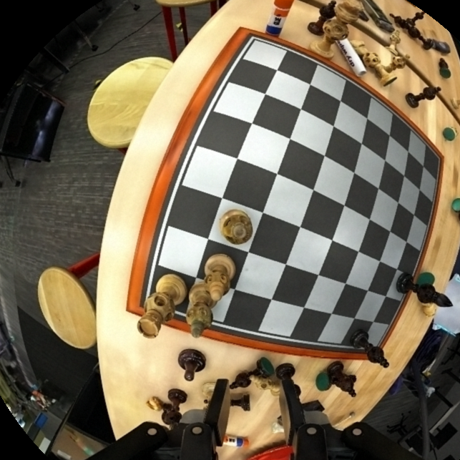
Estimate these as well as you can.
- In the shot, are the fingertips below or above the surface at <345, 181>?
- The fingertips appear below the surface at <345, 181> in the shot.
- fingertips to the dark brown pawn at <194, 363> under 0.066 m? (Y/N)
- N
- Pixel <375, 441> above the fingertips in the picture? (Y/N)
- N.
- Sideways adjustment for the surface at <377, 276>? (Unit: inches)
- Close to 6.0 in to the right.
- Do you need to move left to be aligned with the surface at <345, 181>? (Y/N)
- N
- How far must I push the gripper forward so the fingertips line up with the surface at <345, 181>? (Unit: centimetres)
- Close to 9.3 cm.
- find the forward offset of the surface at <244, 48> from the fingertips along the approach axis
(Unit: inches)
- Approx. 2.0 in.
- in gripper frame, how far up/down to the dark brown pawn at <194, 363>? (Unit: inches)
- It's 2.2 in down.
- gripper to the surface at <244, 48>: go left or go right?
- Left!
